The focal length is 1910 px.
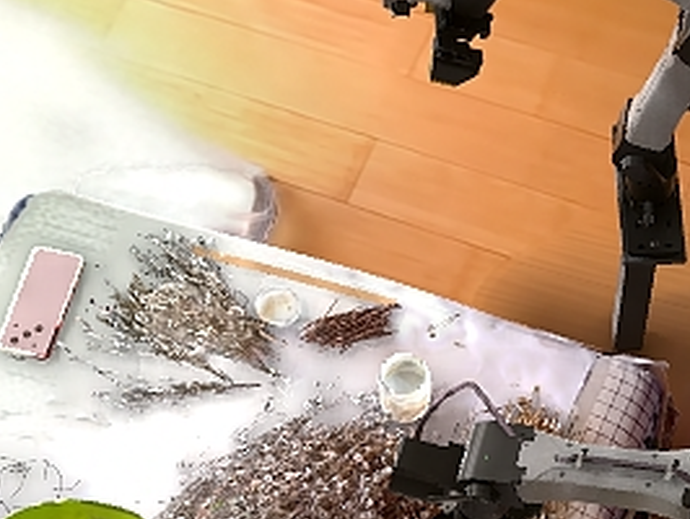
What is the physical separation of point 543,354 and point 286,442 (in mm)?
347

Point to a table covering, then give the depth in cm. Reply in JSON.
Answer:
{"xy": [143, 473], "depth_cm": 237.6}

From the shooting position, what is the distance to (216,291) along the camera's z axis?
2.471 m

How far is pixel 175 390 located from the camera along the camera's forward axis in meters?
2.432

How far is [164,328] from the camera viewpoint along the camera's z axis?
2471 mm

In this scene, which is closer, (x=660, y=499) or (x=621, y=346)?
(x=660, y=499)

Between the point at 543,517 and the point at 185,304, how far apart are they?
0.543 m

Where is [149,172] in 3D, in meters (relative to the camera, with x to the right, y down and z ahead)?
(-0.318, -0.141, 3.090)

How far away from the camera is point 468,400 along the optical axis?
240.1 centimetres

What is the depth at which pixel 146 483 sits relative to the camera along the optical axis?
7.770ft

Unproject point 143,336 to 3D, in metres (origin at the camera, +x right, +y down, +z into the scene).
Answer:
(-0.262, 0.100, 2.474)

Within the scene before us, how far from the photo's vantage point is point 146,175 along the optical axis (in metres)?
3.083

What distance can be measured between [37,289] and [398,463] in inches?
28.76

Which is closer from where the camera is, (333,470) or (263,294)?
(333,470)

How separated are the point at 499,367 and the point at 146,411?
1.483 feet

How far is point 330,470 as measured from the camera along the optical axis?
228.9cm

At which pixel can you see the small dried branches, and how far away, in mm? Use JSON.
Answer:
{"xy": [159, 310], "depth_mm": 2481}

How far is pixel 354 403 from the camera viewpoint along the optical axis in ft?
7.899
